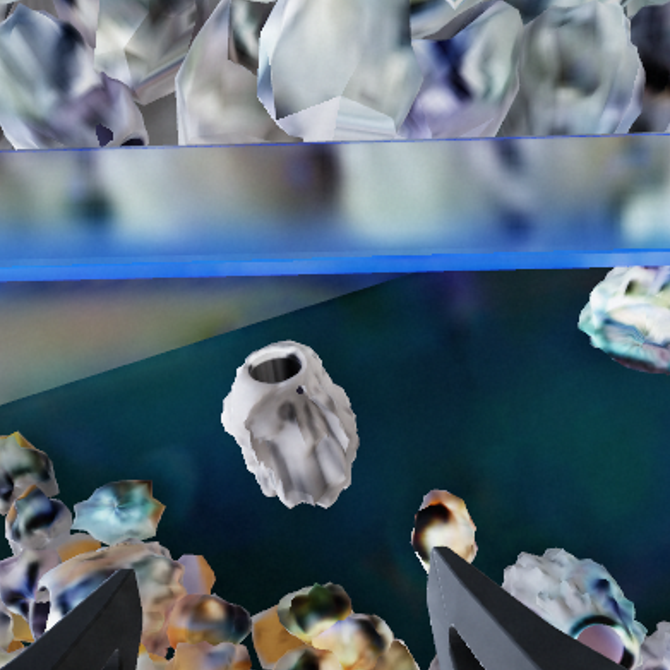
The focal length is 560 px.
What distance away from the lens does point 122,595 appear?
0.305ft

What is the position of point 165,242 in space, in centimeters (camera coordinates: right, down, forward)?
(-3.7, -1.8, 11.9)

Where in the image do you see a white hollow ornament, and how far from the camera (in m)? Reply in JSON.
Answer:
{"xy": [292, 458], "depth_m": 0.155}

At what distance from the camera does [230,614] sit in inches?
6.06

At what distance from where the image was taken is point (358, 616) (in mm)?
166

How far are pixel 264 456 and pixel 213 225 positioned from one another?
2.65 inches

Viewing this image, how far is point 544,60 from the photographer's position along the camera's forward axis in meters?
0.155

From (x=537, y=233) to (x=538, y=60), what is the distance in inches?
2.20

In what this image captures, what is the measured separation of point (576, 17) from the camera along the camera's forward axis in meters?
0.148

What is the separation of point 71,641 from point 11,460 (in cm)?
10.9

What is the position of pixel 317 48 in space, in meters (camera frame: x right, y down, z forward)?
(-0.005, -0.059, 0.126)

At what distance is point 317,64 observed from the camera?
12.6 centimetres

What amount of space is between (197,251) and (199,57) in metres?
0.056

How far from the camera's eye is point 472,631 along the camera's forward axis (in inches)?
3.31

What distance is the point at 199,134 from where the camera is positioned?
0.474 ft
